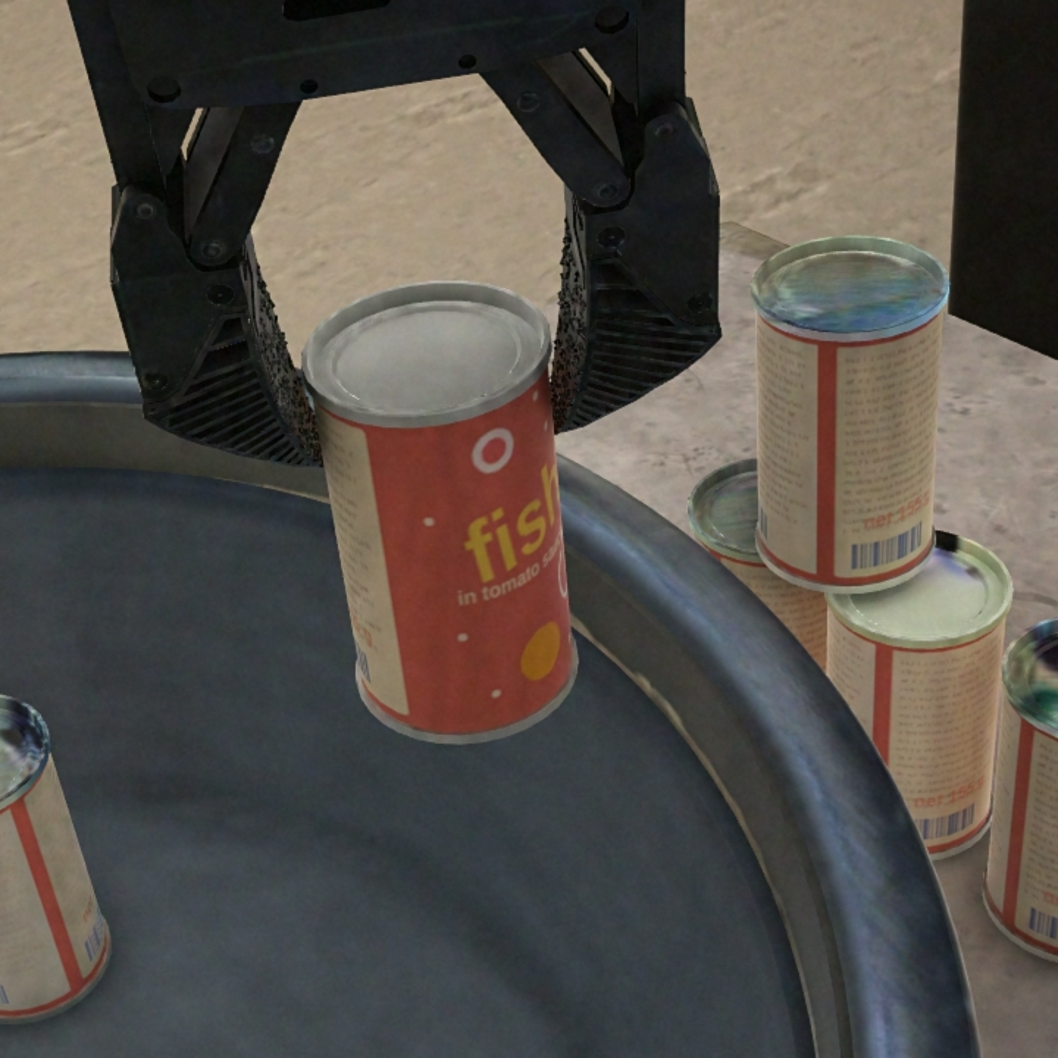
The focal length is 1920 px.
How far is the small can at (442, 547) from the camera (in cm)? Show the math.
Real size ~ 10.1 cm
Edge pixels: (420, 282), (459, 744)
Size in the image = sqrt((459 - 420)**2 + (744 - 282)**2) = 464 px
Depth = focal length * real size / size in the image = 1920 * 10.1 / 464 = 41.8 cm
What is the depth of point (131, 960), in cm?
59.0
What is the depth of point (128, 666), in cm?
62.4
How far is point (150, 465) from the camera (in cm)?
59.0
